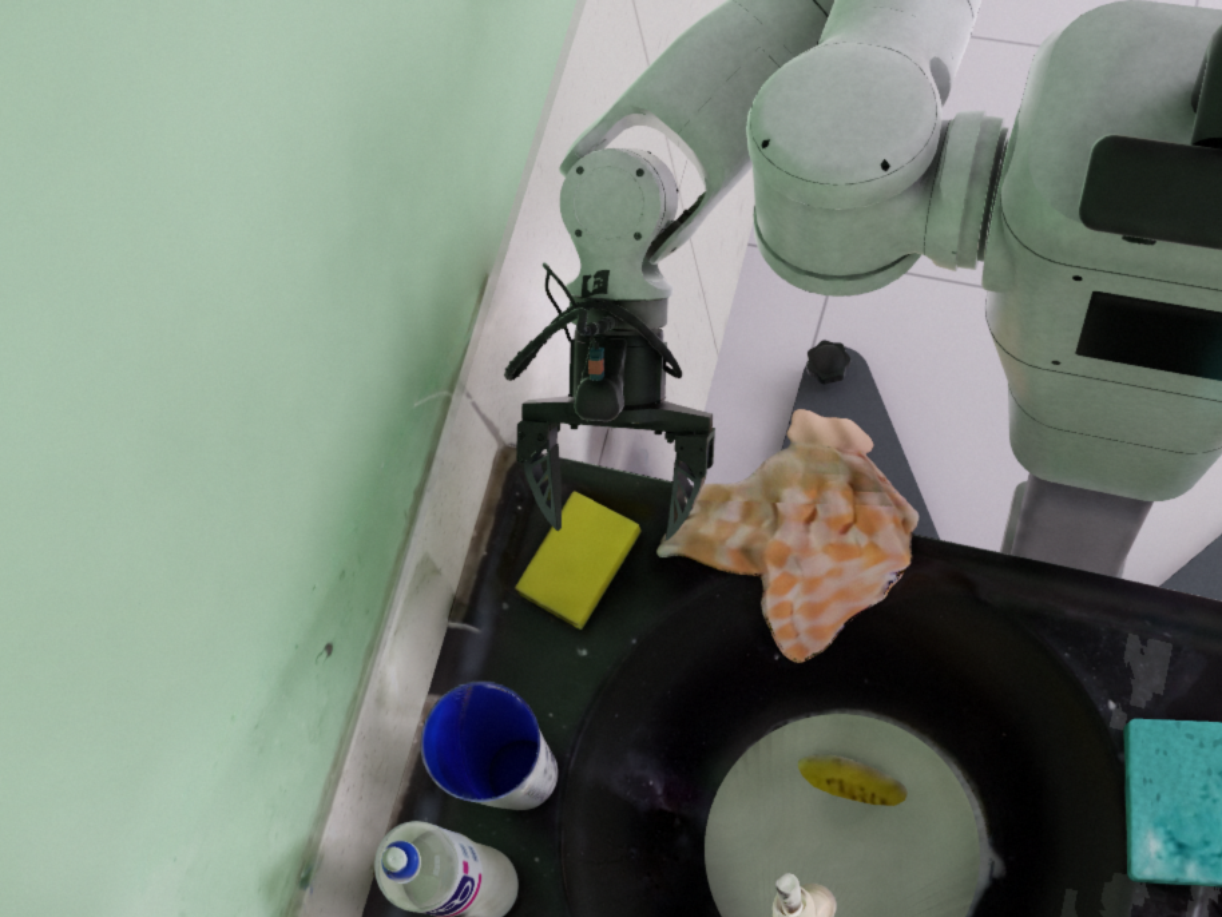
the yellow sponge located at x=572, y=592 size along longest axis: 0.4 ft.
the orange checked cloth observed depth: 4.2 ft.
